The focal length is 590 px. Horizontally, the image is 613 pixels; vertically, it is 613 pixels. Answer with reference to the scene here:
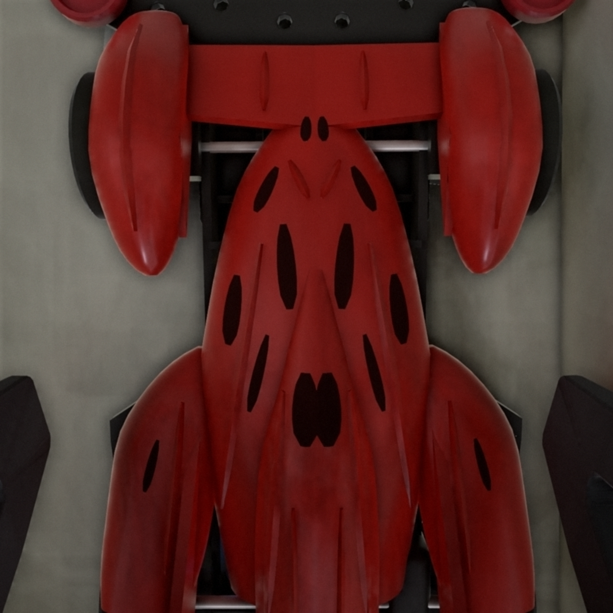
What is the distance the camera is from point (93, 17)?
0.10 metres

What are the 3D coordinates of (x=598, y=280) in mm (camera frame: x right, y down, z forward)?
(51, -5, 102)

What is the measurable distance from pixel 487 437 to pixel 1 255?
9.7 centimetres

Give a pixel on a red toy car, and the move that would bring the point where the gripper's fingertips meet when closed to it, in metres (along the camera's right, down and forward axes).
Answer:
[305,477], offset (0.001, 0.009, -0.007)

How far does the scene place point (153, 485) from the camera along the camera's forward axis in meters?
0.10

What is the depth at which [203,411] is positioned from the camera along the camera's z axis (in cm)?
9.8

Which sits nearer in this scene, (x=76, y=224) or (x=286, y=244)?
(x=286, y=244)

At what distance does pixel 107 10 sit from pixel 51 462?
0.09 m

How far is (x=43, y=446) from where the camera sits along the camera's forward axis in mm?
93

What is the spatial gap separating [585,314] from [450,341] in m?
0.03

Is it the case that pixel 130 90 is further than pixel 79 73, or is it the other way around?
pixel 79 73

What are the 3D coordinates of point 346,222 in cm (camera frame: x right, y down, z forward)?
(0.6, -1.3, 9.3)

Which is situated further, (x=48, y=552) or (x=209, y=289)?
(x=48, y=552)

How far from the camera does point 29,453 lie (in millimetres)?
88

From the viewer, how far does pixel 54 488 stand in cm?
12.2

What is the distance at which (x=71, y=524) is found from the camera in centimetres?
12.3

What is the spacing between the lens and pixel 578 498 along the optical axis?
82 millimetres
